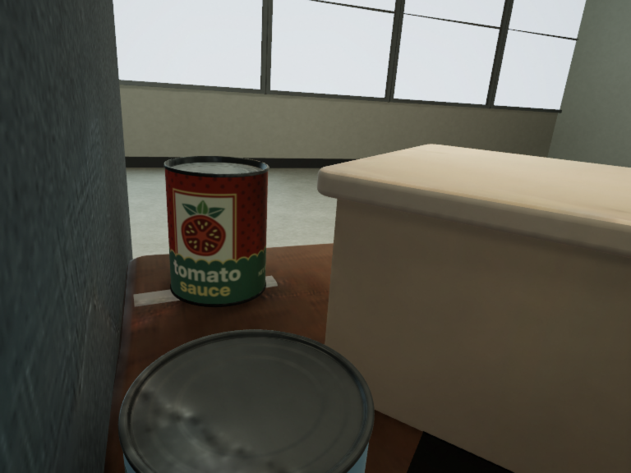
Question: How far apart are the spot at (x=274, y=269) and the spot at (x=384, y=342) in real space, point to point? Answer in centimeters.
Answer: 15.9cm.

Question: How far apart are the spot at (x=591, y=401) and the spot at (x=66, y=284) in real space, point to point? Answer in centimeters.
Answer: 15.8cm.

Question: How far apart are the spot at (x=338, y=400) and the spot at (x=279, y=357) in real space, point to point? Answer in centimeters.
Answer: 2.4cm.

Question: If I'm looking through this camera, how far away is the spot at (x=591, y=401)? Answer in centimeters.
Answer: 13.6cm.

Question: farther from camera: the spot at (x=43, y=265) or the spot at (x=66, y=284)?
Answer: The spot at (x=66, y=284).

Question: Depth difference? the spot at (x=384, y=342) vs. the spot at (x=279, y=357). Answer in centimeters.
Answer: 4.1cm.

